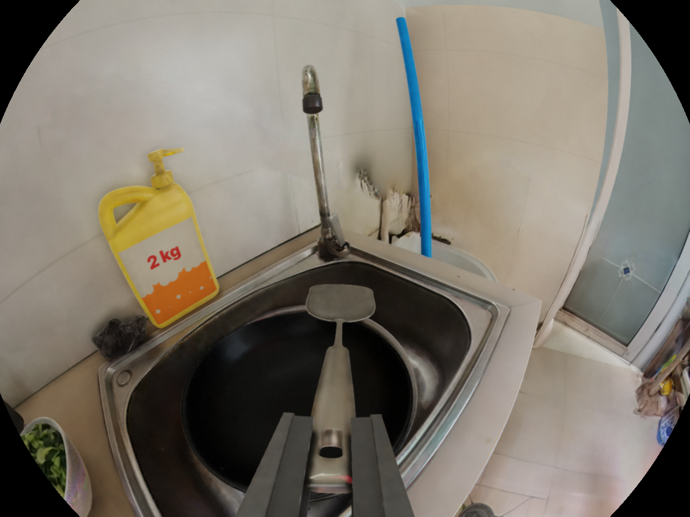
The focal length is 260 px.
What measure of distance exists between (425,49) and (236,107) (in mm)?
698

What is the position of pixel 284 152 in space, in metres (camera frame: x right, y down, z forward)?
(-0.128, -0.225, 0.497)

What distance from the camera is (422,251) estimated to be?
54.9 centimetres

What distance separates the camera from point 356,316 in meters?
0.343

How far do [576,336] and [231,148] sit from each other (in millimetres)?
1661

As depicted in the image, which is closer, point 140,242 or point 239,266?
point 140,242

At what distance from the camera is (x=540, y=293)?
2.765ft

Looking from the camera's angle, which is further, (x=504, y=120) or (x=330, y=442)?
(x=504, y=120)

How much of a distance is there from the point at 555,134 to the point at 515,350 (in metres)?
0.756

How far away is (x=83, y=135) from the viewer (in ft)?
0.658

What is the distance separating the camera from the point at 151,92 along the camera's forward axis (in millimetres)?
258

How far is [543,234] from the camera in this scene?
744 millimetres

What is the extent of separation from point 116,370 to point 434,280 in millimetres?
567

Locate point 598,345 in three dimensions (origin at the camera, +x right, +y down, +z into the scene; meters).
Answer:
(1.366, 0.469, 0.828)

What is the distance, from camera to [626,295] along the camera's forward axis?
0.674 m

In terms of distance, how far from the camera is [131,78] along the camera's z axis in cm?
22.2

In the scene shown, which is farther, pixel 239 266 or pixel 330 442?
pixel 239 266
